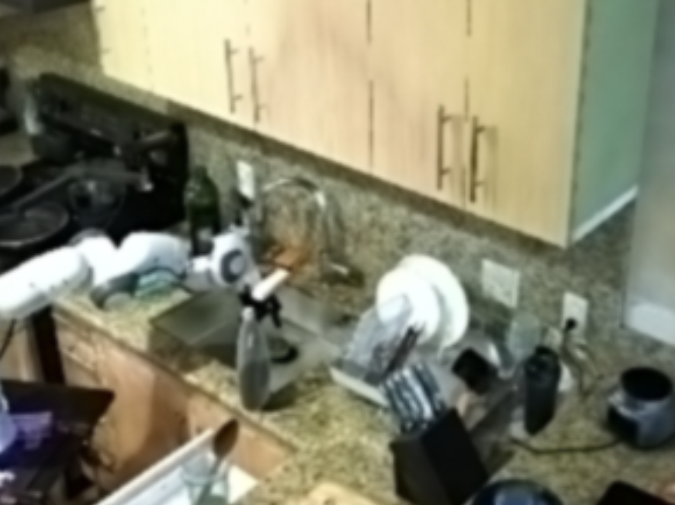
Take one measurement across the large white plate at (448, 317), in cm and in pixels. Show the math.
Physical size ≈ 24.8 cm
Edge pixels: (420, 256), (456, 343)
Size in pixels = √((456 - 420)² + (343 - 256)²) = 94 px
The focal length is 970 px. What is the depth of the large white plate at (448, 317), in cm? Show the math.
Distance = focal length × physical size / size in pixels = 970 × 24.8 / 94 = 255.9 cm
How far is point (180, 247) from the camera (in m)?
2.48
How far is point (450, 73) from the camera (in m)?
2.06
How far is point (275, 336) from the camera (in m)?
2.96
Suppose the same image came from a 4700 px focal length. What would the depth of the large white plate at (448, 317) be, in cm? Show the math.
Distance = focal length × physical size / size in pixels = 4700 × 24.8 / 94 = 1240.0 cm
